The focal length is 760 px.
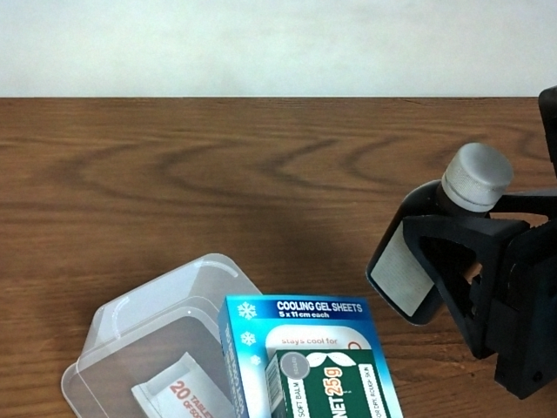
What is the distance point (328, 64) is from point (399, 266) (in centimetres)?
44.8

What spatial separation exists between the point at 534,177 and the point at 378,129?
0.19 meters

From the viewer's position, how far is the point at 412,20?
0.81 m

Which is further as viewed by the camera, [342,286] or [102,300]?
[342,286]

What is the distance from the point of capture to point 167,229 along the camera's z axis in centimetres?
67.2

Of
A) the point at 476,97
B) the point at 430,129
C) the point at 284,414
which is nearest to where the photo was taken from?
the point at 284,414

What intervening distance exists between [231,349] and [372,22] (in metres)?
0.45

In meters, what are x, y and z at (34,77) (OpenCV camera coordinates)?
(-0.229, -0.123, 0.714)

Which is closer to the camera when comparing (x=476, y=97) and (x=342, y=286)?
(x=342, y=286)

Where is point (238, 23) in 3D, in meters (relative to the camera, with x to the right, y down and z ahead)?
(-0.039, -0.181, 0.738)

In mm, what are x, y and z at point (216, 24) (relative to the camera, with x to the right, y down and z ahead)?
(-60, -178, 732)

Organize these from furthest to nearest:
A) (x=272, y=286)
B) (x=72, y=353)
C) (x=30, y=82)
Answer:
1. (x=30, y=82)
2. (x=272, y=286)
3. (x=72, y=353)

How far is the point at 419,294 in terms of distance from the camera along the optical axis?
414 millimetres

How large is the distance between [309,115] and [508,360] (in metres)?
0.54

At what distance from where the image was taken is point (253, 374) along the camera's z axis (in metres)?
0.45

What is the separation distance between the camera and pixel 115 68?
735mm

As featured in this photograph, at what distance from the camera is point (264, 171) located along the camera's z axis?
0.75 meters

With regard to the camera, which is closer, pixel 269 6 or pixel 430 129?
pixel 269 6

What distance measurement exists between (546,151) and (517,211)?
0.57m

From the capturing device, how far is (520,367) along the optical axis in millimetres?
317

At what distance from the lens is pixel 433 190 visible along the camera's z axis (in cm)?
38.9

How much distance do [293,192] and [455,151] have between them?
22.6 centimetres

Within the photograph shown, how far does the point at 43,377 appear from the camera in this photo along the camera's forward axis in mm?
551
